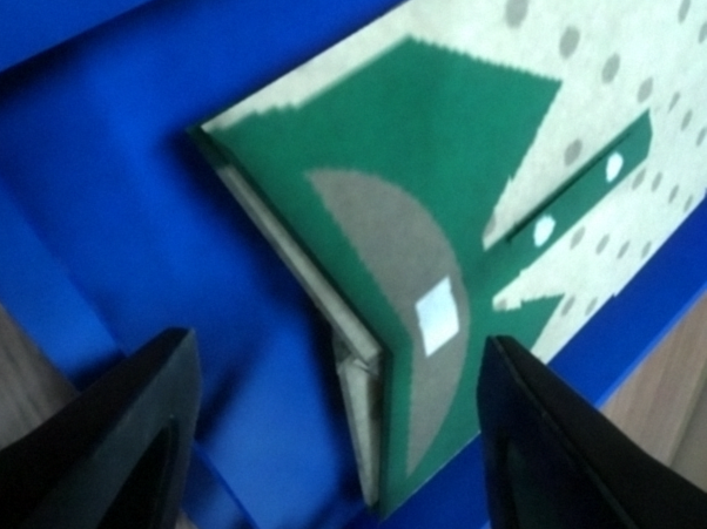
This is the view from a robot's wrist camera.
Input: Check the distance from my fingertips to the surface at column 169, row 207.
Output: 5.1 cm
Input: Forward gap along the approach axis between gripper tips and the surface at column 704, row 160?
Output: 16.8 cm
Input: How much left-right adjustment before the fingers are lined up with the surface at column 704, row 160?
Output: right by 15.3 cm
